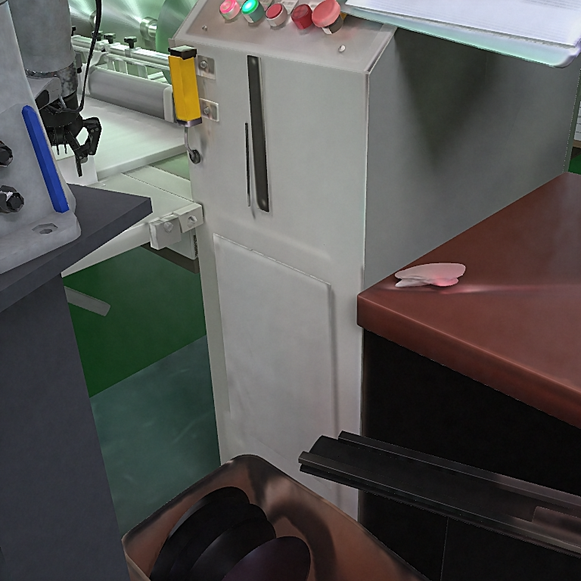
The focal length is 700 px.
The estimated depth of the dark metal bar near (361, 456) from the camera is 79.6 cm.
From where the picture was taken, the dark narrow strip near (260, 179) is about 105.8 cm away.
The red emergency stop near (322, 13) lies at a distance from the dark metal bar near (361, 456) of about 54.9 cm.
For the red emergency stop near (322, 13) versus the recessed panel near (256, 340), the deeper object is the recessed panel.
The camera sees the surface at (355, 384) at a depth of 108.9 cm.
The estimated depth of the surface at (59, 176) from the camera is 46.8 cm.
Along the camera's viewing axis, the surface at (223, 535) is 119.5 cm out.
How much farther the surface at (540, 122) is than the surface at (324, 247) from the camera: 21.0 cm.
